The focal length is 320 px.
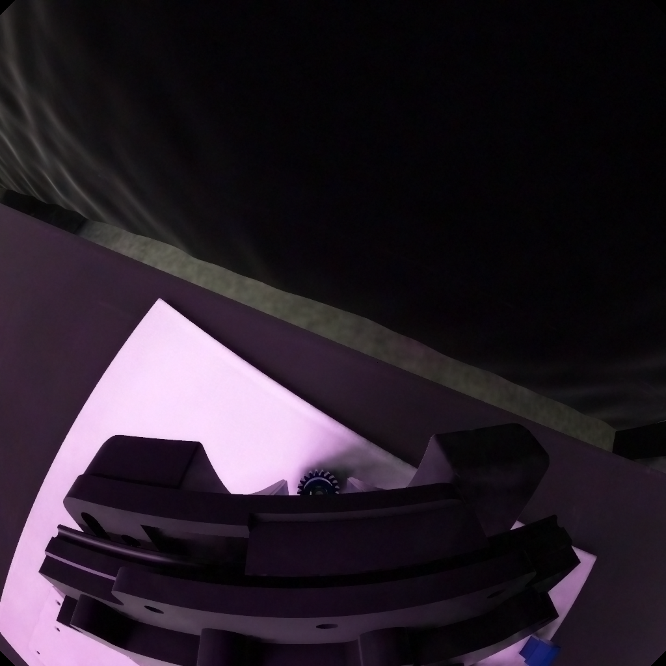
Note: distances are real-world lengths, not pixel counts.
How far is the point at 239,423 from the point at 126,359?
88mm

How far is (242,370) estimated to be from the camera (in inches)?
7.06

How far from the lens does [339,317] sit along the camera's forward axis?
1027 millimetres

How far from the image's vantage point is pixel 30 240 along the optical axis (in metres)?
0.211

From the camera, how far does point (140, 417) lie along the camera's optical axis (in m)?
0.164

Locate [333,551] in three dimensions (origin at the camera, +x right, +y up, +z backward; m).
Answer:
(0.000, -0.025, -0.030)

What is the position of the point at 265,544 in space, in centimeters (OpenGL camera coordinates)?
(-0.8, -2.5, -3.1)

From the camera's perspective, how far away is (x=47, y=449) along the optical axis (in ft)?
0.503

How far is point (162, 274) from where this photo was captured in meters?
0.205

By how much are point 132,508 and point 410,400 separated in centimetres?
17.2

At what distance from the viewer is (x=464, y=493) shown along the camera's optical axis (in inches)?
1.66

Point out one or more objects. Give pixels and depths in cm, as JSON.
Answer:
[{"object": "blue small gear", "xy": [320, 480], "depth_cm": 14.3}]

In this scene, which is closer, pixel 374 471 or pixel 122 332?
pixel 374 471

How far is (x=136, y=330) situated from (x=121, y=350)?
0.017 meters

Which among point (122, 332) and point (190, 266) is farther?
point (190, 266)

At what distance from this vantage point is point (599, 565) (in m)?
0.143

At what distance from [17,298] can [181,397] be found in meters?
0.215

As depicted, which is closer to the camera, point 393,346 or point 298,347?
point 298,347
